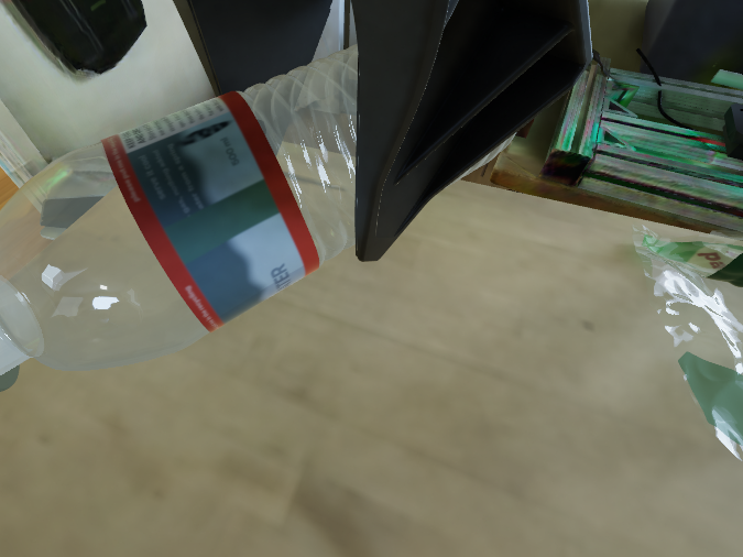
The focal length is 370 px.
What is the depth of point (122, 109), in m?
1.585
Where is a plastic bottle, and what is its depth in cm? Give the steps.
Position in the image: (239, 215)
Opposite edges: (106, 137), (185, 347)
Apparent size = √((185 − 106)² + (347 − 137)²) = 224 px
Physical size ≈ 6.0 cm
Depth = focal length × physical size / apparent size = 370 × 6.0 / 224 = 9.9 cm
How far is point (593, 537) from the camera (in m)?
0.134
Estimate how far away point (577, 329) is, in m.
0.186
